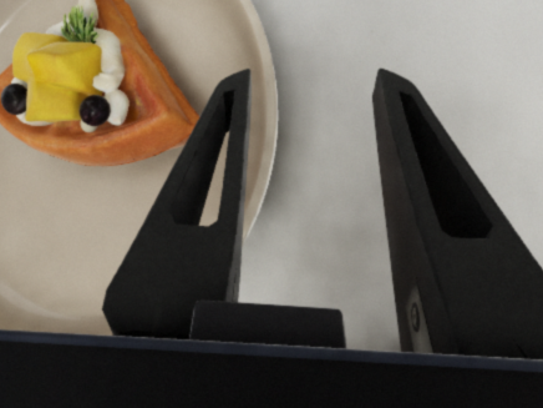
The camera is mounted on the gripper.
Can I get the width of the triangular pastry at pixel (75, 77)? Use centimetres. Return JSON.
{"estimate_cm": 7}
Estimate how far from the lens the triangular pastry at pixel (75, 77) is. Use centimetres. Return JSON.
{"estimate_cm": 19}
